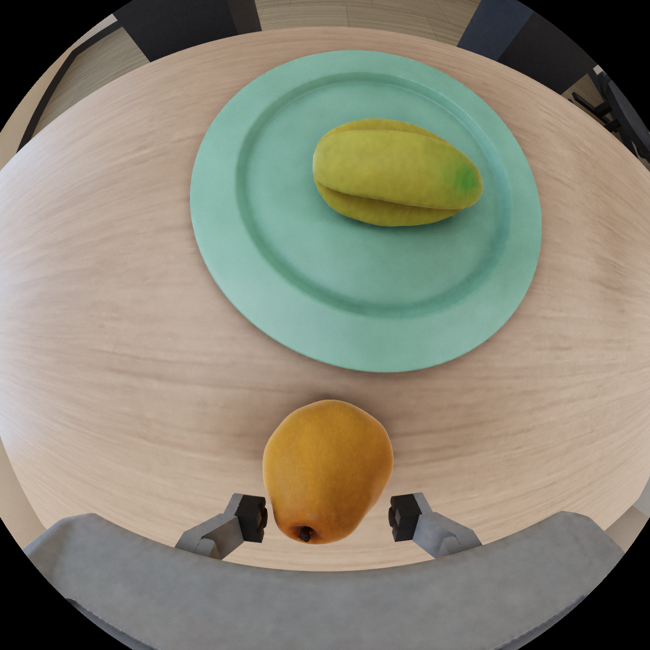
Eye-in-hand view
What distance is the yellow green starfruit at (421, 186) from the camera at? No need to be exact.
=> About 0.09 m.
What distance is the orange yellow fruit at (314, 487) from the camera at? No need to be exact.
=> About 0.09 m.
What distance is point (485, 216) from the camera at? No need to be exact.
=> About 0.14 m.
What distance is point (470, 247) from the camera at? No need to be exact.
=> About 0.15 m.
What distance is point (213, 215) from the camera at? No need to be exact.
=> About 0.14 m.
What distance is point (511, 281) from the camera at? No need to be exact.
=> About 0.14 m.
